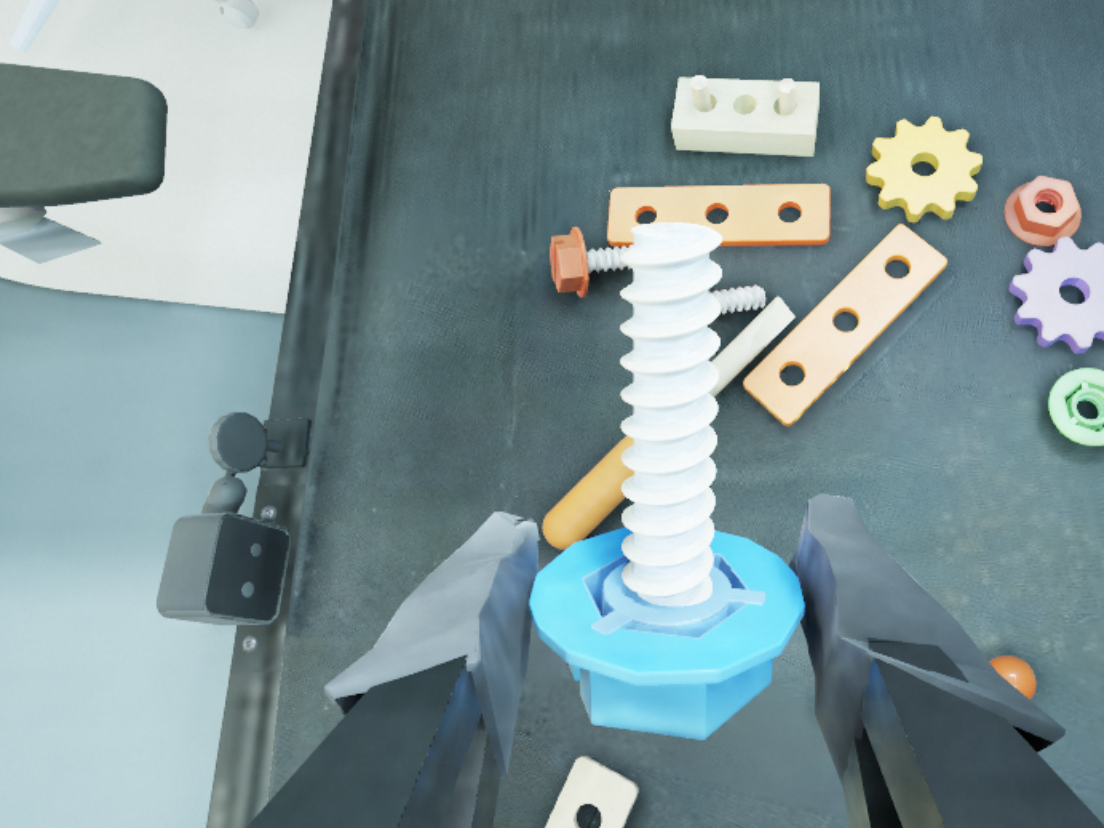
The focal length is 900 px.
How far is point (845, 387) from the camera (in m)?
0.417
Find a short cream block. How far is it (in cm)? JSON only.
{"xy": [777, 112], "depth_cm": 45.5}
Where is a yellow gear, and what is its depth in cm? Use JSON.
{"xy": [940, 197], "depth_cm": 42.9}
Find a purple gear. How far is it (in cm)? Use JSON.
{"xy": [1095, 320], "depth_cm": 40.0}
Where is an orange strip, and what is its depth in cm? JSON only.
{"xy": [740, 202], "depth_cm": 44.7}
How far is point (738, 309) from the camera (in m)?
0.428
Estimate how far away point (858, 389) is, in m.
0.416
